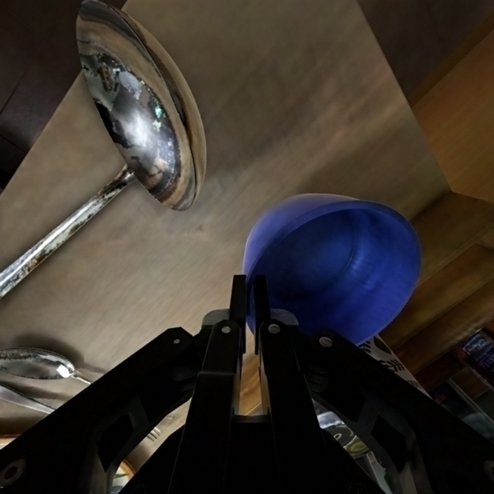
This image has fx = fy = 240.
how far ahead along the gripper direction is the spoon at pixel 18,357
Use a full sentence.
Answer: Measured along the approach axis, the fingertips are short of the spoon at pixel 18,357 by 4.0 centimetres.
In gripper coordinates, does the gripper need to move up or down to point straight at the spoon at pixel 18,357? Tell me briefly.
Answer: The gripper should go down.
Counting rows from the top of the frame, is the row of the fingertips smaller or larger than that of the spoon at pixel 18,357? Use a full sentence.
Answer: The row number is smaller for the fingertips.
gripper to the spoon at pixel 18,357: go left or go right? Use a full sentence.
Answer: To grasp the spoon at pixel 18,357, the jaws have to slide left.
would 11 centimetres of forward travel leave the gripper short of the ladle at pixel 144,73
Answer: No
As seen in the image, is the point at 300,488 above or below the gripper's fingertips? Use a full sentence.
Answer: The point at 300,488 appears below the gripper's fingertips in the image.
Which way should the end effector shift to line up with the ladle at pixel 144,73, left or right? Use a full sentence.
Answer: Compared with the jaws, the ladle at pixel 144,73 is off to the left.
